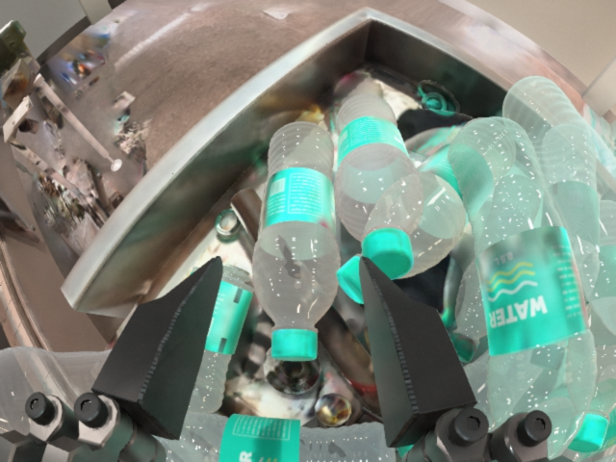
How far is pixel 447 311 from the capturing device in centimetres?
22.5

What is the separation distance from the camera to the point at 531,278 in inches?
4.57

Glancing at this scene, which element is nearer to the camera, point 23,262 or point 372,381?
point 372,381

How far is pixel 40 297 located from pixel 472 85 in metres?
0.651

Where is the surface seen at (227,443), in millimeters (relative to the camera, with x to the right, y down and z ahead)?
(-53, 140, 141)

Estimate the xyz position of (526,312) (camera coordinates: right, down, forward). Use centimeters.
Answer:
(11.7, 4.4, 11.3)

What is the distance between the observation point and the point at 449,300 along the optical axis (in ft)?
0.750

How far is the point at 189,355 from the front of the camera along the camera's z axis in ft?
0.200

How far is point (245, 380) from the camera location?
0.769 ft

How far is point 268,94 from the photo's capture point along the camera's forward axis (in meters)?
0.249

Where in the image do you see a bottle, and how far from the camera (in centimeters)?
[295,274], 17.3 centimeters

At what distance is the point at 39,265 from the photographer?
0.301 metres

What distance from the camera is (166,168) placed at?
0.699 feet

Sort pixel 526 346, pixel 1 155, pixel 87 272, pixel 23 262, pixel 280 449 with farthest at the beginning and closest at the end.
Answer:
pixel 1 155 > pixel 23 262 > pixel 87 272 > pixel 280 449 > pixel 526 346

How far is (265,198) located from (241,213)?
5.0 cm

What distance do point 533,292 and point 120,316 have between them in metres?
0.349

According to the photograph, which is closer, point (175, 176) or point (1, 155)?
point (175, 176)

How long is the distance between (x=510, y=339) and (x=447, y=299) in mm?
113
